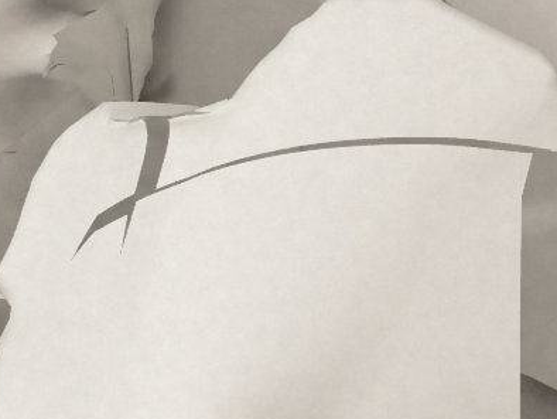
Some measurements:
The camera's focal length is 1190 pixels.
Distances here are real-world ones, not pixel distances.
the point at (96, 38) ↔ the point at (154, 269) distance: 14.1 cm
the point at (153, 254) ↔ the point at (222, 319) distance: 2.5 cm
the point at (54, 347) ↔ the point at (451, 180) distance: 8.8 cm
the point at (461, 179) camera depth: 17.0 cm
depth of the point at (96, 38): 31.1 cm
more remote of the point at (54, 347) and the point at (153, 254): the point at (54, 347)
